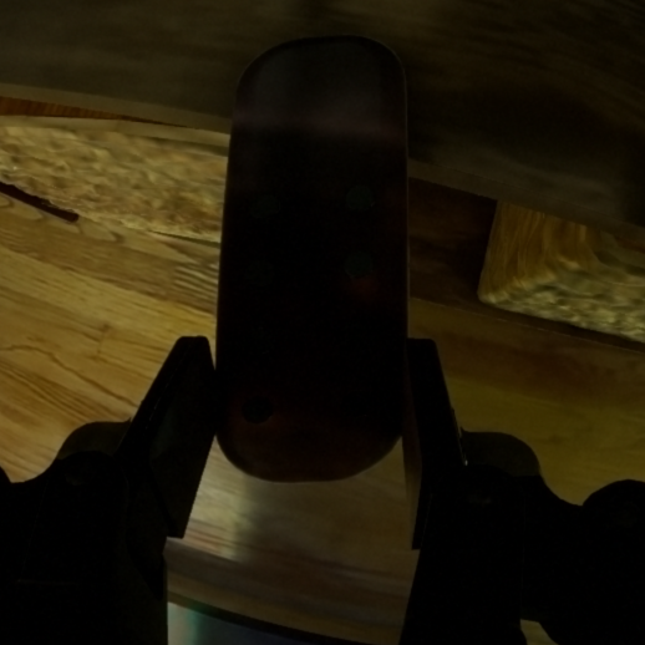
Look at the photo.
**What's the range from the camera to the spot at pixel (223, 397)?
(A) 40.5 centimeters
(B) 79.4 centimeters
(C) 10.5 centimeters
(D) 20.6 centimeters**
C

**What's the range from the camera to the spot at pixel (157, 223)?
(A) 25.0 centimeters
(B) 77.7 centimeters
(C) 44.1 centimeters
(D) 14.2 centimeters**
C

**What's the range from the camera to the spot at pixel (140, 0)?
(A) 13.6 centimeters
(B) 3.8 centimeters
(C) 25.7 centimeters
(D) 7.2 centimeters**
A

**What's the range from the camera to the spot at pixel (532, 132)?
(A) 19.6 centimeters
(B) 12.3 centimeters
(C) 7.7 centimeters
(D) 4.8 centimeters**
B

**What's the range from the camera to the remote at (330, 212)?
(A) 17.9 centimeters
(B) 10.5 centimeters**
B

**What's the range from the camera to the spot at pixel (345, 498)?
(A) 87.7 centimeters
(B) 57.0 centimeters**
B

